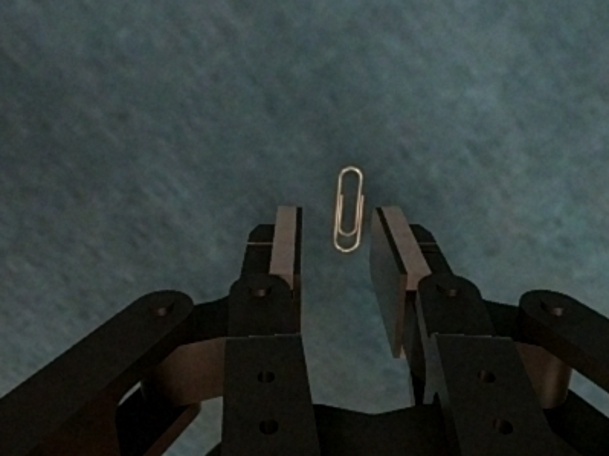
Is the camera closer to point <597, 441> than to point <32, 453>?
No.
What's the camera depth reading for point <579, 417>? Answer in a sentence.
The z-distance from the camera to point <579, 417> is 10.7 centimetres.
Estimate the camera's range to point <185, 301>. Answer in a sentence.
Point <185, 301> sits 10.5 centimetres from the camera.
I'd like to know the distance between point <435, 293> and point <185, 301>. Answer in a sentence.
The real-world distance between point <435, 293> and point <185, 301> is approximately 4.8 centimetres.
